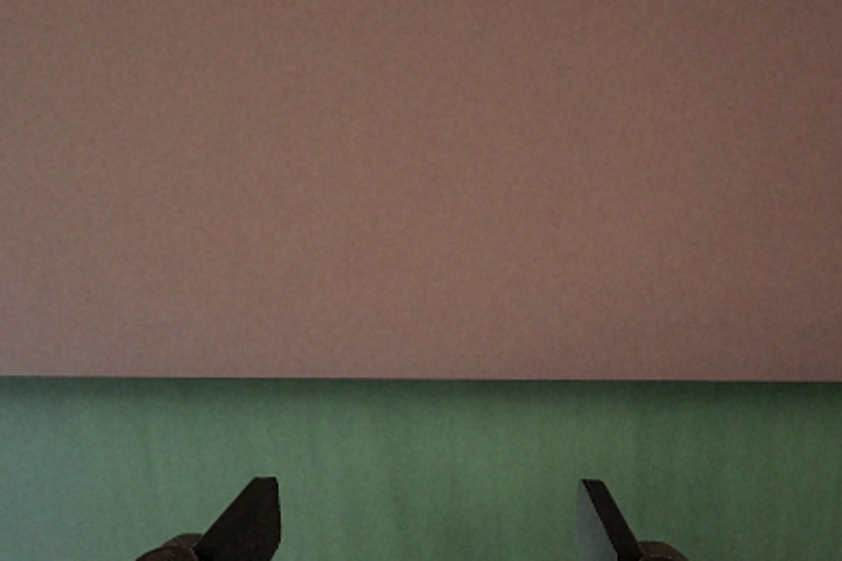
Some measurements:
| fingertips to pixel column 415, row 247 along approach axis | 18 mm. |
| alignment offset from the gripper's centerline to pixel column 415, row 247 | Left 5 mm, then up 74 mm. |
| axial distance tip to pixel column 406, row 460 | 39 mm. |
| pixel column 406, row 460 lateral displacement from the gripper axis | Left 11 mm. |
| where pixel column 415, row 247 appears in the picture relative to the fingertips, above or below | Above. |
